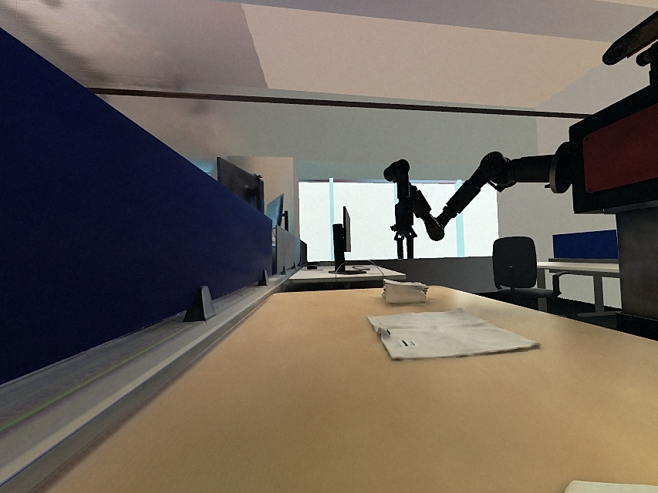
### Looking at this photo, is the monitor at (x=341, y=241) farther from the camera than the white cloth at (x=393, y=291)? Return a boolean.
True

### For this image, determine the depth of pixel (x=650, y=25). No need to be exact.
19 inches.

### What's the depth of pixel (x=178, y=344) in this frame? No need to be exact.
17 inches.

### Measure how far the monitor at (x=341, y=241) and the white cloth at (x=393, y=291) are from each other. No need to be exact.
39 inches.

